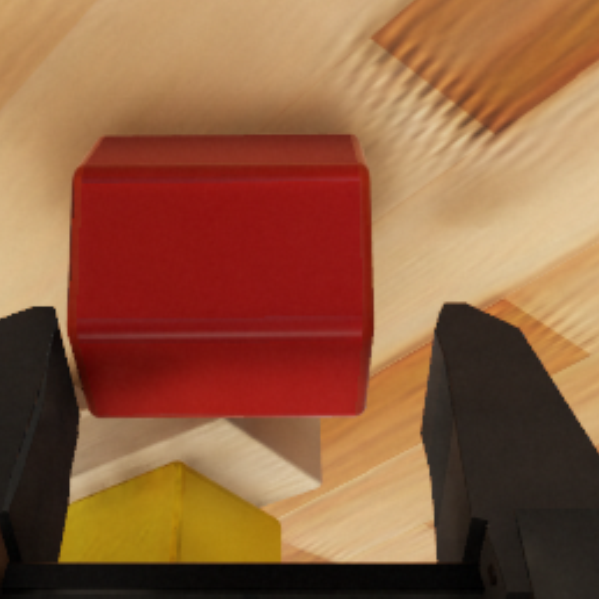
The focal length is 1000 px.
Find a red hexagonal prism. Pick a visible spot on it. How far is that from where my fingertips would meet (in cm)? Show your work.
Where the fingertips would meet: at (251, 357), depth ≈ 14.6 cm
Red hexagonal prism: at (231, 330), depth ≈ 13.1 cm
Ahead = object depth − fingertip depth = 13.1 − 14.6 = -1.5 cm
Right of the fingertips ≈ -0.2 cm
Down from the fingertips ≈ -0.5 cm
Total distance = √(ahead² + right² + down²) = √((-1.5)² + (-0.2)² + (-0.5)²) = 1.6 cm
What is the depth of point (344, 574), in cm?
11.3
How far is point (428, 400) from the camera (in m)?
0.14
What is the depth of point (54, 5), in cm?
13.8
